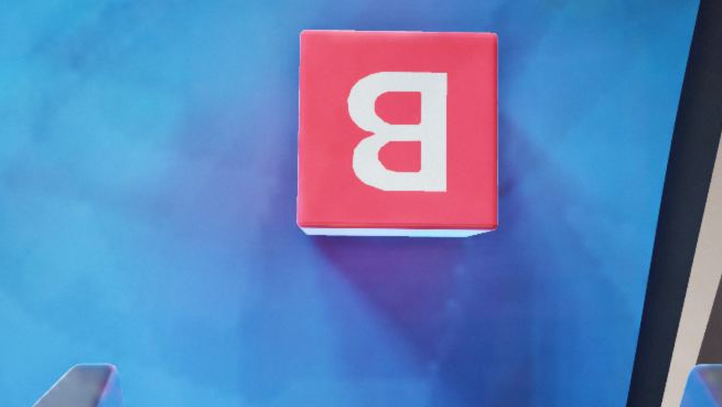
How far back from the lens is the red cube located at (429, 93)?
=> 0.134 m
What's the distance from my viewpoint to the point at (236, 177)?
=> 0.163 m
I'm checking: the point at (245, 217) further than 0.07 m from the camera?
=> yep
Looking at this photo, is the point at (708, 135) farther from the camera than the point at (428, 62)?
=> yep
